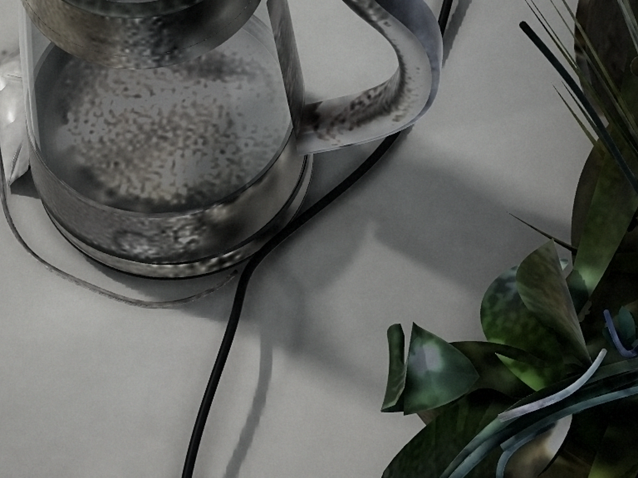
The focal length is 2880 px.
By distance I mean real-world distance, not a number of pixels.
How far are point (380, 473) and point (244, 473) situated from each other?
74 millimetres

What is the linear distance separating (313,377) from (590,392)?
0.265m

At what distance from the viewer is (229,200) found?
5.178ft

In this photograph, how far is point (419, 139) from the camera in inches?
65.95

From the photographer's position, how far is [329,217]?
1650 mm

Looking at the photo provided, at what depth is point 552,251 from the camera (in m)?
1.313

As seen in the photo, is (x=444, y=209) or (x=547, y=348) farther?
(x=444, y=209)

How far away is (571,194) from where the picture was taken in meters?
1.653

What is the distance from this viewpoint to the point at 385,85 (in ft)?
5.199

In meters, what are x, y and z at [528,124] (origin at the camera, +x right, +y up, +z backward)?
(0.122, 0.066, -1.678)

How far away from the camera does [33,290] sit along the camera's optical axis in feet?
5.348

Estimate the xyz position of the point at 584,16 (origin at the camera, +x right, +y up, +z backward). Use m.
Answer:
(0.146, 0.123, -1.591)

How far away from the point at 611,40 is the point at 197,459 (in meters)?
0.339

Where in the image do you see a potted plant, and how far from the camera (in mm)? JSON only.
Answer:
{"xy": [632, 406], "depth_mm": 1382}

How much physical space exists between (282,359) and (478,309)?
0.374ft

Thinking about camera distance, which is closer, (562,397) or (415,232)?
(562,397)

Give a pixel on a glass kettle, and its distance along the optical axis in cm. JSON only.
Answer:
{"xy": [134, 92], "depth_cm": 148.2}

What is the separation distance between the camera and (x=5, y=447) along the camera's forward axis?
158.0 cm

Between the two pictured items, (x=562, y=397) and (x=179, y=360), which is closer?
(x=562, y=397)
